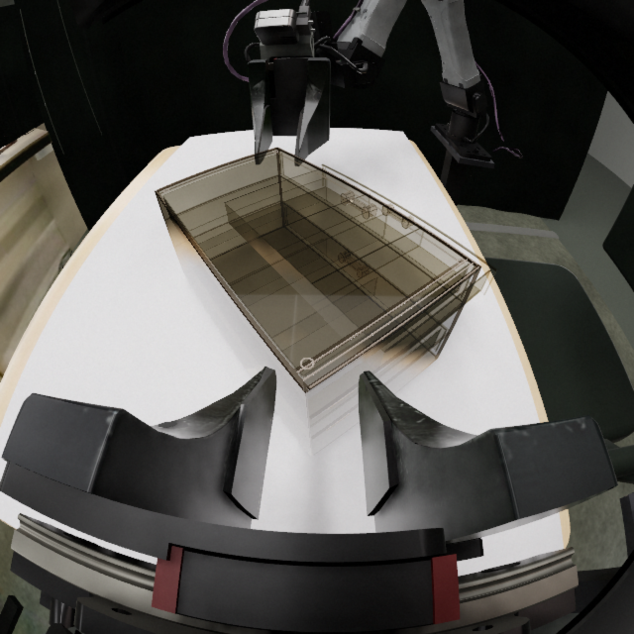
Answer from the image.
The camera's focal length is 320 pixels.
[INFO] d(point (515, 75), the smoky clear drawer box near (391, 296)) (cm): 180.6
[INFO] the smoky clear drawer box near (391, 296) z distance from camera (cm): 16.3
[INFO] camera-nearest of point (515, 75) and point (323, 151): point (323, 151)
[INFO] point (155, 122) depth (cm): 134.2
[INFO] farther-by point (501, 57) vs point (416, 172) (cm): 53.4
[INFO] point (463, 562) depth (from camera) (cm): 15.5
[INFO] spatial distance point (501, 57) to point (416, 172) (cm): 136.7
[INFO] depth reading for point (171, 256) (cm): 35.3
